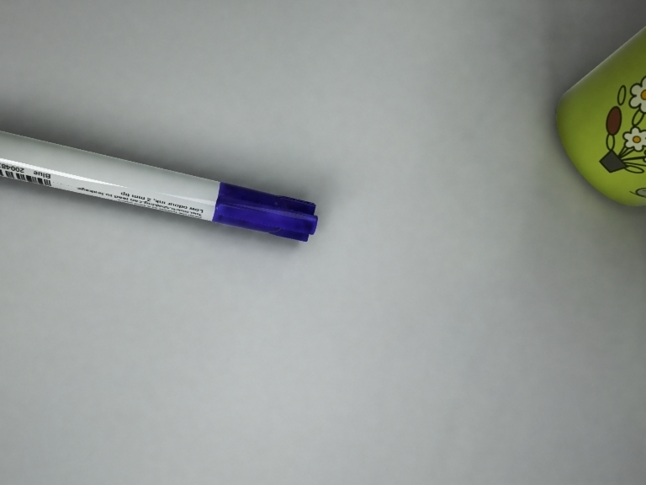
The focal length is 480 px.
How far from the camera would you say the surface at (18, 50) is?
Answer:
18.4 cm
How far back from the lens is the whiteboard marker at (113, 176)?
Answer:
16.3 cm
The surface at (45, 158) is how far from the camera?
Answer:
15.7 cm
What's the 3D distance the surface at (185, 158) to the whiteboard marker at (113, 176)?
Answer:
3.5 cm
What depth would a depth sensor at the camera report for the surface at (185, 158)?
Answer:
19.2 cm
